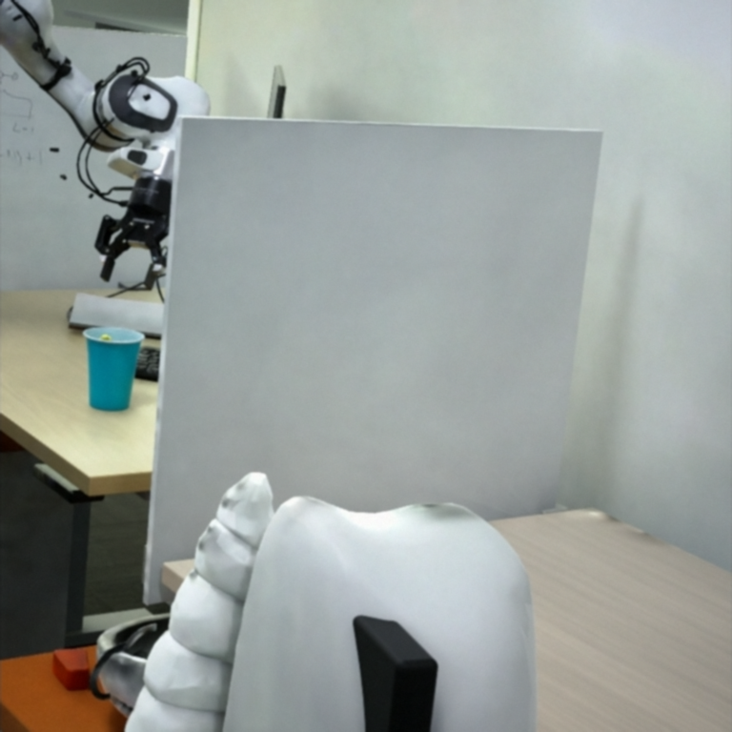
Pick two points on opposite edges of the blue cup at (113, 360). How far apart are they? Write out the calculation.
Actual size ~ 14.0 cm
Edges: (113, 327), (113, 411)
Size in the image = 411 - 327 = 84 px
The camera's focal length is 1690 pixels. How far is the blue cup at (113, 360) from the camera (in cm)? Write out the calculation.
Distance from the camera = focal length * actual size / size in the image = 1690 * 14.0 / 84 = 281.7 cm
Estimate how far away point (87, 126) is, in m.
2.73
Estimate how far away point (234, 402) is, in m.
2.18
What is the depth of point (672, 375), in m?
2.49
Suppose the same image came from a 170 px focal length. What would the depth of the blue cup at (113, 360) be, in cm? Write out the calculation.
Distance from the camera = focal length * actual size / size in the image = 170 * 14.0 / 84 = 28.3 cm
